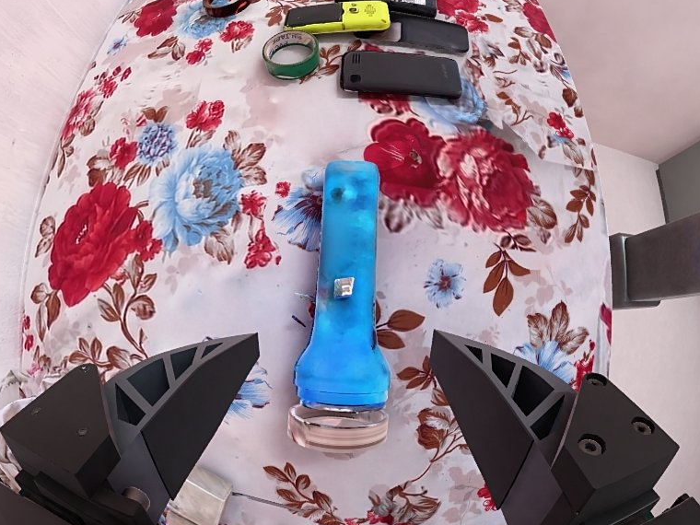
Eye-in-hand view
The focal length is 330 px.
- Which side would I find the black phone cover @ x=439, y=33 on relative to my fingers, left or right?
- Right
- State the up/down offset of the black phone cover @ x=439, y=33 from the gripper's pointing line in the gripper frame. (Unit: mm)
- 215 millimeters up
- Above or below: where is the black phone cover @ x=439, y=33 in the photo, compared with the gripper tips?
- Above
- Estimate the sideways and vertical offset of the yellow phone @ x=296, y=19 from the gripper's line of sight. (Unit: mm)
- 49 millimeters to the left and 225 millimeters up
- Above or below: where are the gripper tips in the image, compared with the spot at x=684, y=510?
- Above
